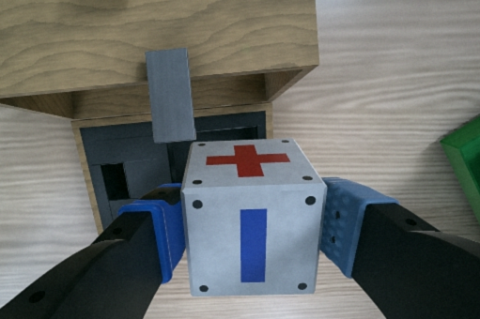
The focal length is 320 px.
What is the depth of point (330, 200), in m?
0.103
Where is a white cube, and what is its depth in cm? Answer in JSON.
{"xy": [247, 233], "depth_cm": 10.9}
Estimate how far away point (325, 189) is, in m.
0.102
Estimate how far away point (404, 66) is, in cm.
19.5
